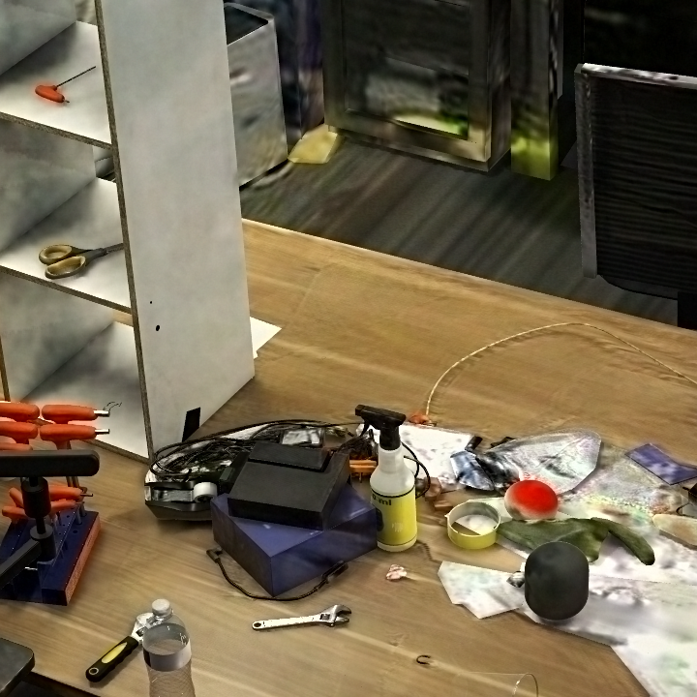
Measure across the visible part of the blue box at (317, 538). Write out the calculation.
Real span: about 24.3 cm
Edges: (221, 547), (376, 533)
Span in the image = sqrt((376 - 221)^2 + (547 - 533)^2) = 156 px
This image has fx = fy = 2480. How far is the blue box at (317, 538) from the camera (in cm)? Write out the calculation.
Depth = focal length * real span / span in the image = 2480 * 24.3 / 156 = 386.3 cm
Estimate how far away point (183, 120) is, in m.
3.846
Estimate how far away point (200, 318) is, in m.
4.057
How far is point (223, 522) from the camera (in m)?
3.846
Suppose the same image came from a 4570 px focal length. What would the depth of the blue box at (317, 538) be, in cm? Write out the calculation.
Depth = focal length * real span / span in the image = 4570 * 24.3 / 156 = 711.9 cm
